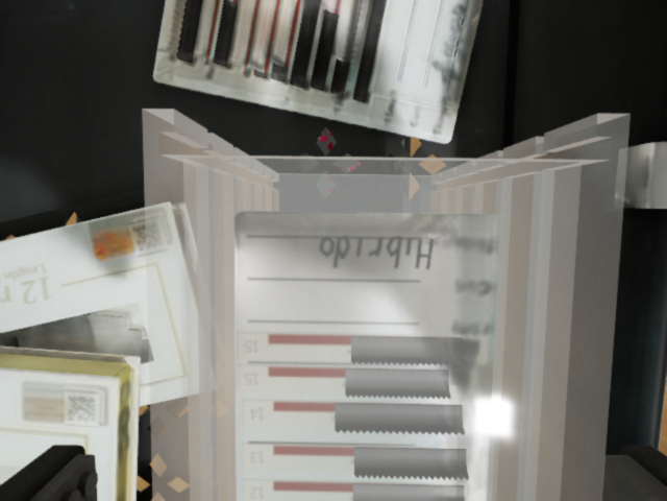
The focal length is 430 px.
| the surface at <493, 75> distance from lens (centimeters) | 14.0 |
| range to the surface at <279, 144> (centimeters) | 14.3 |
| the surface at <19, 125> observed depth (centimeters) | 14.3 |
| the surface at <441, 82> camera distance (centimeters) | 13.9 |
